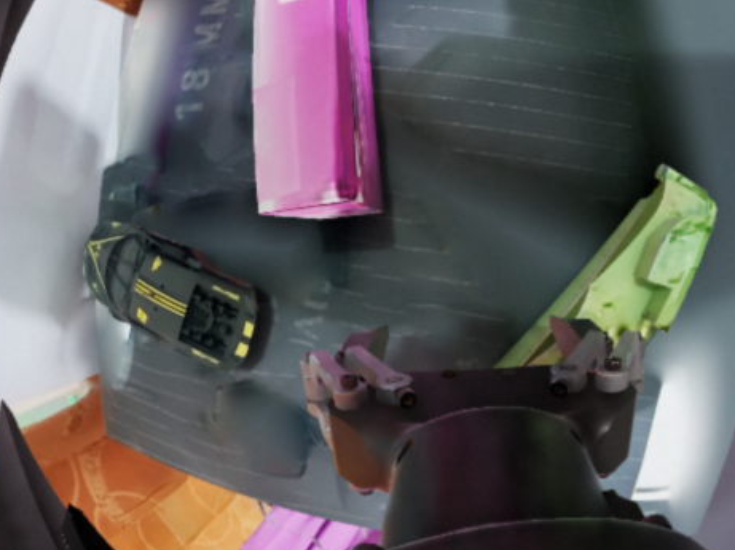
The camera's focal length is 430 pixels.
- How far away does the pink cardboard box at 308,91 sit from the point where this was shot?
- 8.2 inches
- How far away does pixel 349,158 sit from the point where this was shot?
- 8.4 inches
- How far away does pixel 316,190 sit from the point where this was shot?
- 8.4 inches
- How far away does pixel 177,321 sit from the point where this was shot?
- 12.5 inches
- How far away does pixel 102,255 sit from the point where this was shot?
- 13.9 inches
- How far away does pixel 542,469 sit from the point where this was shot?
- 2.6 inches
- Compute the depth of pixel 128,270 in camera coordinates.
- 12.8 inches
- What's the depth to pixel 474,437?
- 3.1 inches
